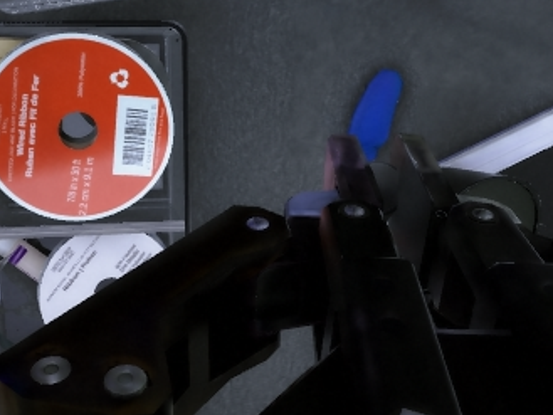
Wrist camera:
Prompt: How far into the scene is the orange-red ribbon spool at (24, 99), counting from the camera, in millimetres?
Response: 334

Prompt: Of the spot at pixel (347, 125) and the spot at pixel (173, 350), which lies nearer to the camera?
Response: spot at pixel (173, 350)

Prompt: Depth estimate for the spot at pixel (382, 39), please. Measure in millimetres.
Response: 421

Prompt: what's the real distance the orange-red ribbon spool at (24, 99) to the spot at pixel (382, 39)
Measure in millimetres.
Response: 215

